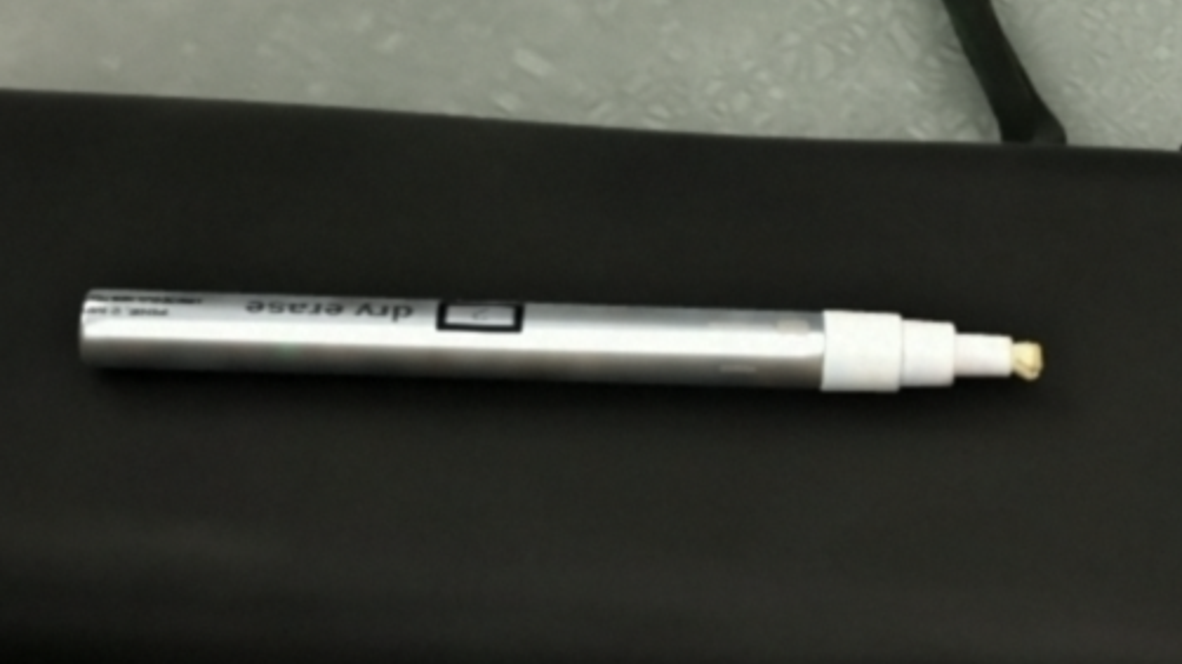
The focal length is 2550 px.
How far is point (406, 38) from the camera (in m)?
0.459
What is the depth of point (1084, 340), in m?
0.359
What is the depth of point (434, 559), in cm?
32.8
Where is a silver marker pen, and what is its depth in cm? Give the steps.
Position in the image: (389, 342)
Edge pixels: (80, 328), (1040, 356)
Size in pixels = √((1040 - 80)² + (356 - 328)²) = 960 px
Real size ≈ 12.8 cm
Depth = focal length · real size / size in pixels = 2550 · 12.8 / 960 = 34.0 cm
